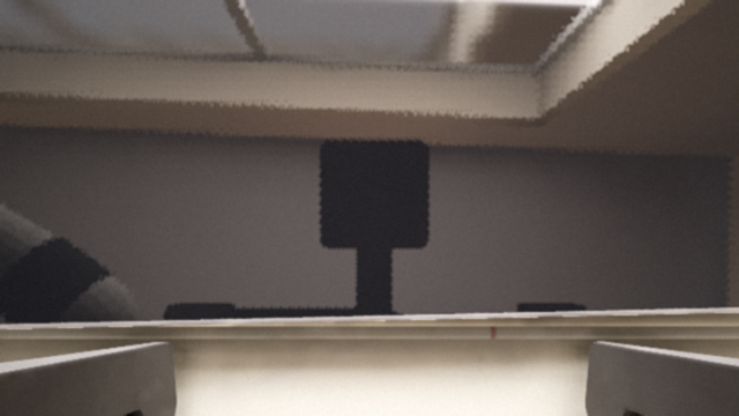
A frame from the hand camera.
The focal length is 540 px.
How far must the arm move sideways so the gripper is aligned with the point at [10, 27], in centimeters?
left: 7.1 cm
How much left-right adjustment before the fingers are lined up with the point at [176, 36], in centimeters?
left: 3.9 cm
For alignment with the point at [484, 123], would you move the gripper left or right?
right
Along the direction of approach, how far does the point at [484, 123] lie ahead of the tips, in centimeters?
~0.6 cm
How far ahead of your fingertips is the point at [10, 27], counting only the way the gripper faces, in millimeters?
~12 mm
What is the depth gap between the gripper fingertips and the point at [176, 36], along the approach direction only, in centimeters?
~1.2 cm
